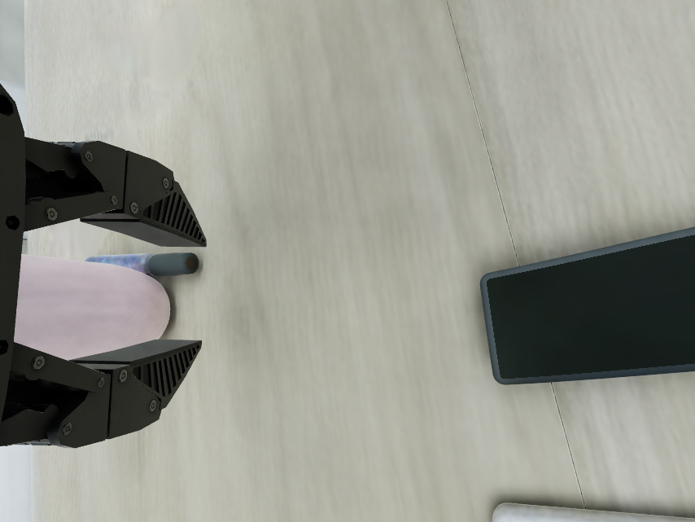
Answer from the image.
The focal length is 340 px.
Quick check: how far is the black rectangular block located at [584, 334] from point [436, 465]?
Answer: 9.5 centimeters
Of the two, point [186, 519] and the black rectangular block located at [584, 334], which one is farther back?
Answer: point [186, 519]
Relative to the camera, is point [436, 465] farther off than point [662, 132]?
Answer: yes
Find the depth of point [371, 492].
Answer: 17.7 centimeters
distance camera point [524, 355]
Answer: 12.4 centimeters
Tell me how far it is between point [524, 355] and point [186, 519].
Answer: 26.0 centimeters
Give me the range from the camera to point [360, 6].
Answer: 21.0 centimeters
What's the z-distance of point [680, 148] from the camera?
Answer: 13.8 centimeters
